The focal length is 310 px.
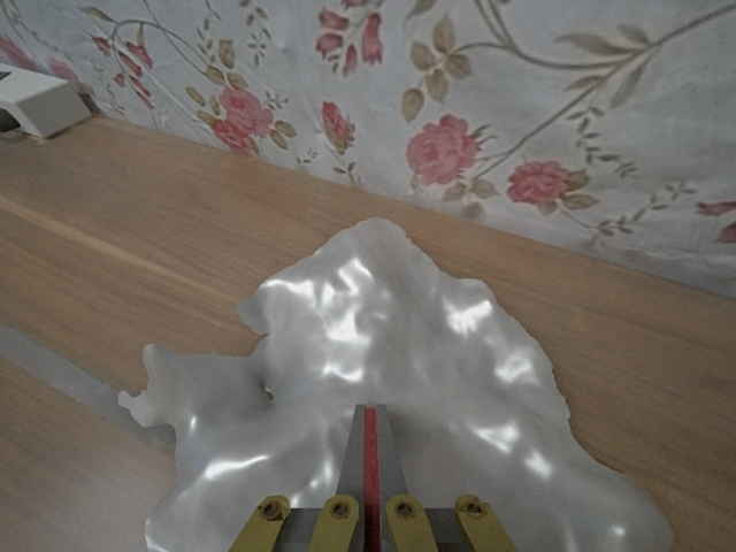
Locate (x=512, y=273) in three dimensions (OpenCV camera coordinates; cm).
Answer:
(12.7, -0.3, 27.1)

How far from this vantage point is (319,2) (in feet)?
0.729

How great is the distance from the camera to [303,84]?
0.903 ft

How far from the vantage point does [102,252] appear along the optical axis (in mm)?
287

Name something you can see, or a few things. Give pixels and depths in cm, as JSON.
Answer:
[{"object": "white power outlet box", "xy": [30, 114], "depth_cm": 37.5}]

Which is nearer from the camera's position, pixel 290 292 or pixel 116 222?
pixel 290 292

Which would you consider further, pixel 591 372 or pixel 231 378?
pixel 591 372

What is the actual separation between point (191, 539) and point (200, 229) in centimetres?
24.7

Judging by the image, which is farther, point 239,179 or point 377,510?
point 239,179

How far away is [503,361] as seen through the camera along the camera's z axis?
0.702 feet

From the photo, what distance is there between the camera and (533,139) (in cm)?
24.6

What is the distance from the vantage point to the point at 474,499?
91mm

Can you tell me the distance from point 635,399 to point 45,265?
1.595ft

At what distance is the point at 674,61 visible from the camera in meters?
0.185

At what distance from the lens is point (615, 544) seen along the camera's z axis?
5.18 inches

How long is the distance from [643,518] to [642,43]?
10.07 inches

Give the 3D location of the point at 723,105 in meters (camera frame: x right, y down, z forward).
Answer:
(0.216, -0.104, 0.187)

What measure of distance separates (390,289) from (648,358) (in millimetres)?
199
